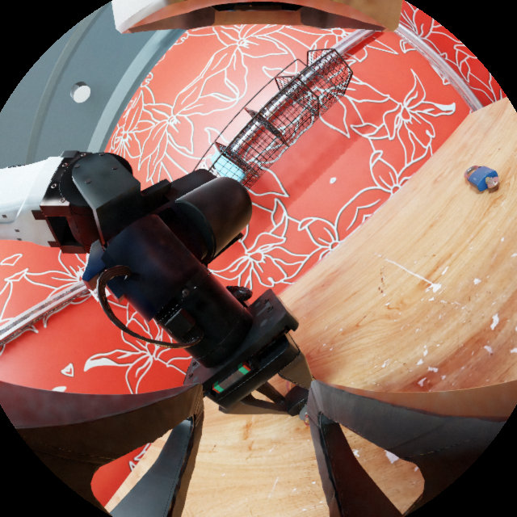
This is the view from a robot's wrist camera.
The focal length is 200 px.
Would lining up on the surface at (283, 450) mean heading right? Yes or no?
Yes.

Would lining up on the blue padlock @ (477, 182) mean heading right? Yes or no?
Yes.

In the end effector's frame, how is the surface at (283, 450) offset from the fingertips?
Right: 0.8 inches, then down: 4.1 inches, then forward: 2.6 inches.

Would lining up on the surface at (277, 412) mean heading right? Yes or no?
Yes.

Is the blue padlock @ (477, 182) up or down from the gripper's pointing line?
Up.

